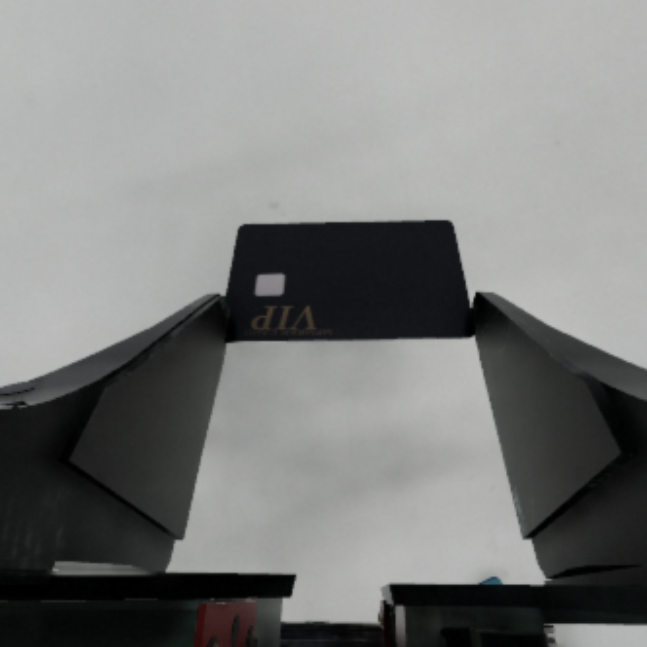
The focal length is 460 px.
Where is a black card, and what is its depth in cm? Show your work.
Position in the image: (406, 269)
Edge pixels: (228, 283), (465, 279)
Size in the image = √((465 - 228)² + (283 - 279)²) = 237 px
True size ≈ 8.6 cm
Distance from the camera = focal length × true size / size in the image = 460 × 8.6 / 237 = 16.7 cm
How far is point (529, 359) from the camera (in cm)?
10.8
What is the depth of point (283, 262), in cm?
17.1
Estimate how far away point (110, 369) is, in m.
0.090
